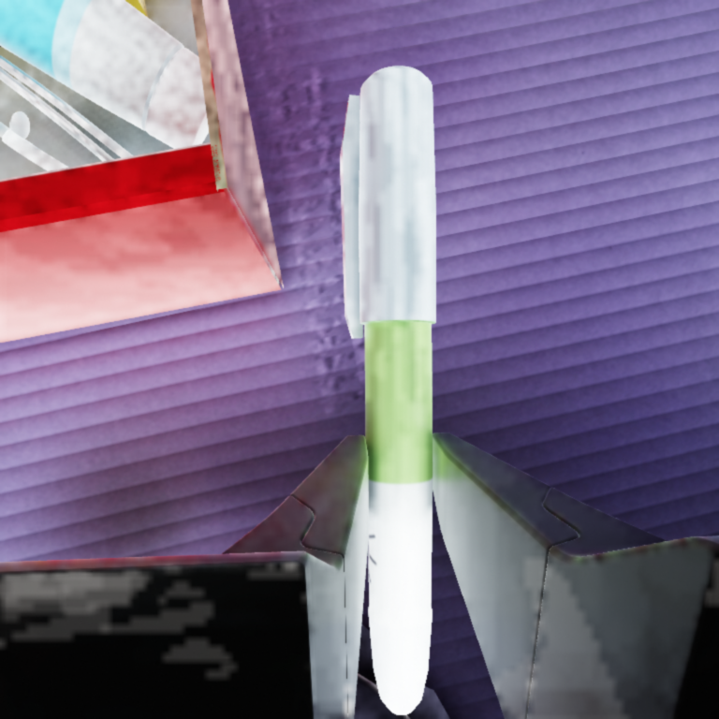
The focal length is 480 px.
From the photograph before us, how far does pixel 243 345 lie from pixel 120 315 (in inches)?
1.85

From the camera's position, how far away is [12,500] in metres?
0.188

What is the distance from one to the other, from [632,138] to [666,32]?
0.157ft

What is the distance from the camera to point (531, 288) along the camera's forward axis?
19.6cm

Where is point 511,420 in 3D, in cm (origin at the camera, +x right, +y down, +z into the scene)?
(6.2, 2.5, 19.6)

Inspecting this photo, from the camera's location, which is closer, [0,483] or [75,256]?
[75,256]

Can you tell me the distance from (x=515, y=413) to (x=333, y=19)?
17.8cm

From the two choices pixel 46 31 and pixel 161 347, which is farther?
pixel 161 347

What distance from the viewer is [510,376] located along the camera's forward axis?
19.6 cm

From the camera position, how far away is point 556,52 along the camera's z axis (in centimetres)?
19.8

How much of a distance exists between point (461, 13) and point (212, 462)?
0.211 m

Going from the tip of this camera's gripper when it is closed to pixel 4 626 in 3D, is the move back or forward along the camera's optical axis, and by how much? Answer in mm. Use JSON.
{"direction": "back", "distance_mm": 75}

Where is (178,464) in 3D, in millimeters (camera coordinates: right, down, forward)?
(-72, 42, 191)

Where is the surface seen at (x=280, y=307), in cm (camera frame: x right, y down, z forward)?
(-3.2, -2.1, 19.3)

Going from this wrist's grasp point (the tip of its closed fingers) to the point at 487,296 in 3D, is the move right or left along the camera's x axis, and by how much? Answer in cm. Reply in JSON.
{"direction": "right", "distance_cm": 4.5}

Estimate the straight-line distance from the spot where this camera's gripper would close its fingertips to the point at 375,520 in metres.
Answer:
0.015

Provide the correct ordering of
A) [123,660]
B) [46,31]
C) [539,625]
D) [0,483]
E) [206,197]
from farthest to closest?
[0,483] → [46,31] → [206,197] → [539,625] → [123,660]

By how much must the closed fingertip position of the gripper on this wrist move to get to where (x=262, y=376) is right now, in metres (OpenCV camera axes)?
(-0.046, -0.015, 0.083)

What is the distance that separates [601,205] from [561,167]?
0.023m

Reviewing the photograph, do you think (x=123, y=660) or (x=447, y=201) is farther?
(x=447, y=201)

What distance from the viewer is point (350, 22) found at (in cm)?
19.6

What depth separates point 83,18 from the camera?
0.480 feet

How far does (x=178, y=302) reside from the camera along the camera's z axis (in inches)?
7.07

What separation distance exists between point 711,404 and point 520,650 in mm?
182

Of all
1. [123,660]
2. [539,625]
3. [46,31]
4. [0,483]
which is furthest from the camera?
[0,483]

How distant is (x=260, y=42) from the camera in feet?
0.639

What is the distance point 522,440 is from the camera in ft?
0.642
